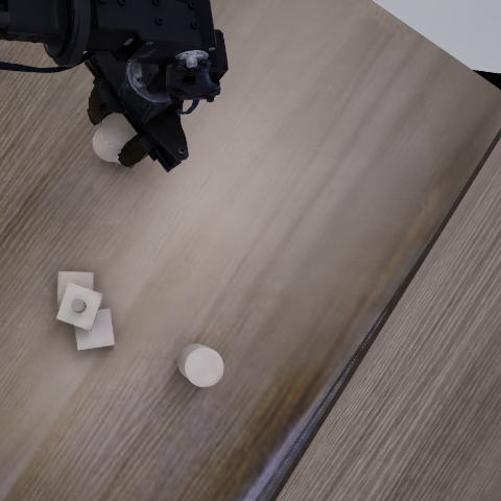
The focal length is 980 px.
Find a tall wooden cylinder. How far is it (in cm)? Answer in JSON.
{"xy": [199, 371], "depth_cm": 72.2}
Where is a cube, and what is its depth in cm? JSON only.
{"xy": [94, 303], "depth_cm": 75.4}
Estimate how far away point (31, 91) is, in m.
0.821
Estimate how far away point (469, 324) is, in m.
0.689
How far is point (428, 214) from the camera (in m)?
0.830
